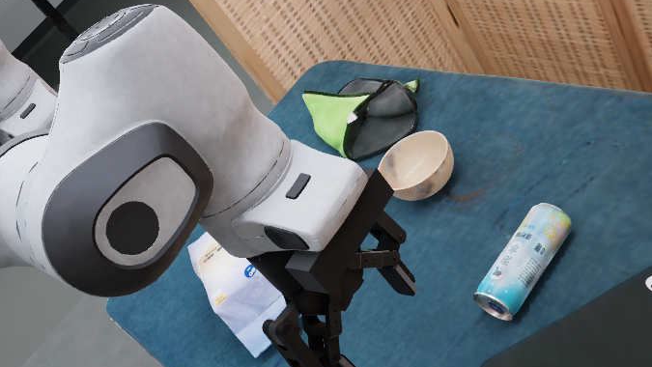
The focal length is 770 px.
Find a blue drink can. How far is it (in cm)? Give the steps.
Pixel: (535, 240)
Edges: (488, 313), (558, 207)
Size in the image = √((558 - 488)² + (313 - 207)²) = 127 px
Real size ≈ 15.6 cm
Distance from the camera = focal length · real size / size in the image = 770 · 15.6 / 127 = 94.6 cm
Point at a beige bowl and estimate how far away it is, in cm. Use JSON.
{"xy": [420, 167], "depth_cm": 120.6}
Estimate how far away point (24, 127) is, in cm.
84.2
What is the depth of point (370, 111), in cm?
137.2
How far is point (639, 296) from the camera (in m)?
0.861
